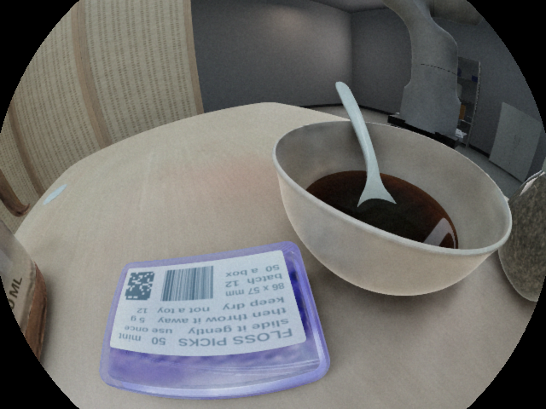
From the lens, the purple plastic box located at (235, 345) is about 43 millimeters away.
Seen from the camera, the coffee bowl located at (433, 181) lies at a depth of 100 millimeters.
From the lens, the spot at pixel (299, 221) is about 63 millimeters away.
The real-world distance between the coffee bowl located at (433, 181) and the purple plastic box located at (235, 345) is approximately 144 millimeters.
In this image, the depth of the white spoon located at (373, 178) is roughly 103 millimeters.
